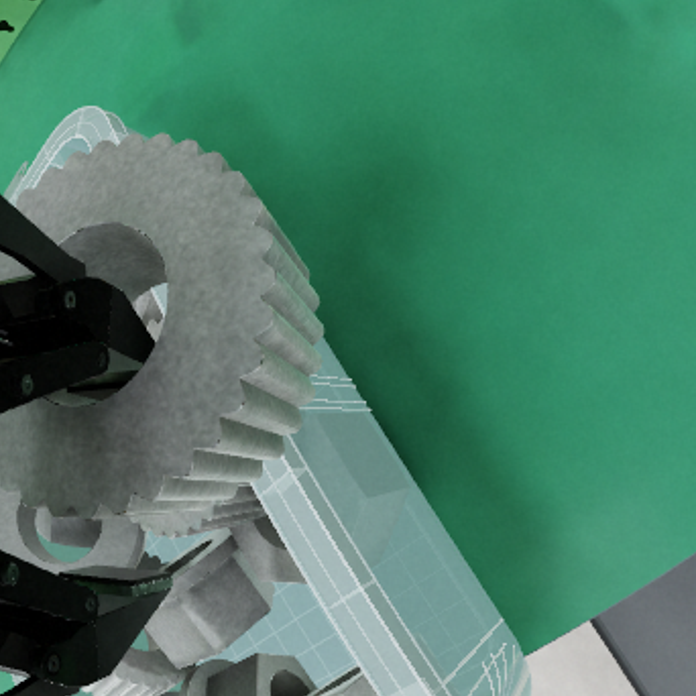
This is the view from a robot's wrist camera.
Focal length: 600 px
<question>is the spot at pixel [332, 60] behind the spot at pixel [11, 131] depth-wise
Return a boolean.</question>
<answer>false</answer>
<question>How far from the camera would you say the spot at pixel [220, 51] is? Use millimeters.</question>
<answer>445</answer>
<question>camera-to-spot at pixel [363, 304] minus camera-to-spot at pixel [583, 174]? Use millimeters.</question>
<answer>59</answer>
